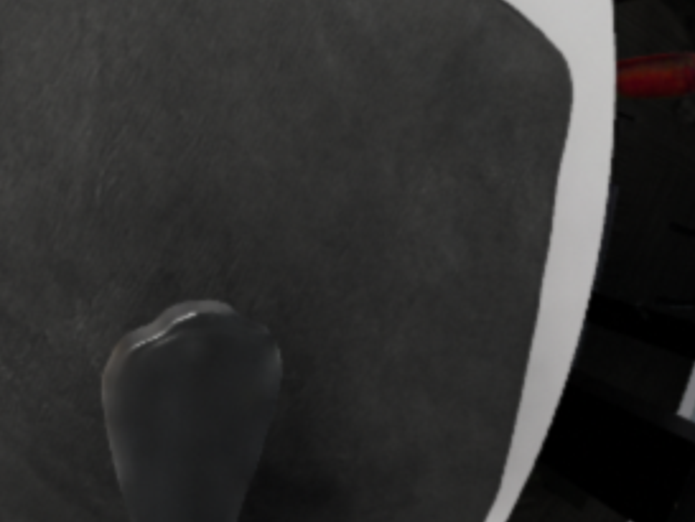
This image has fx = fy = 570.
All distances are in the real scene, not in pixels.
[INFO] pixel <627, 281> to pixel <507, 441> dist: 1.412 m.
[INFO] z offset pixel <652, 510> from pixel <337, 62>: 0.133 m.
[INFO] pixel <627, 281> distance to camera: 1.467 m.
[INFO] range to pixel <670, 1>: 1.407 m.
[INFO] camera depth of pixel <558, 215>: 0.246 m.
